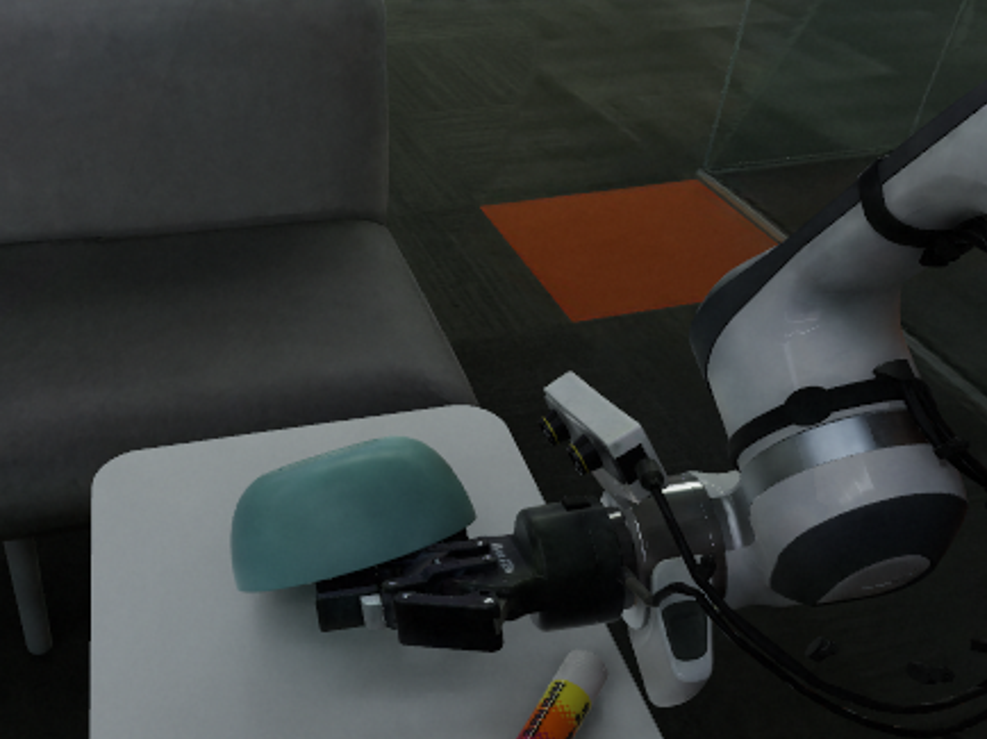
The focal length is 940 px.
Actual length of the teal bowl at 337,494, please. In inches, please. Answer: 6.0 in.
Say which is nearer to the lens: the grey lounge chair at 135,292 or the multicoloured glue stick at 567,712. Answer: The multicoloured glue stick.
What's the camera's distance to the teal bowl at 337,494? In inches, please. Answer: 22.3 in.
